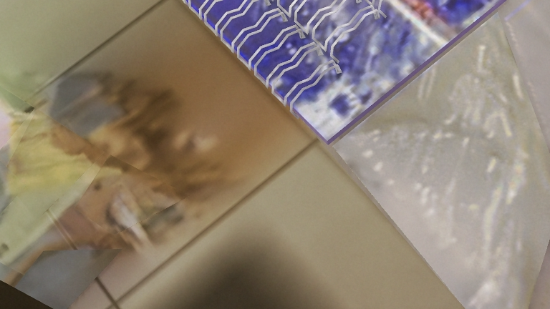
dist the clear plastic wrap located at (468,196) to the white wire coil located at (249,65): 7.3 centimetres
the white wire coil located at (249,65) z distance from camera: 22.5 centimetres
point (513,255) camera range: 19.7 centimetres
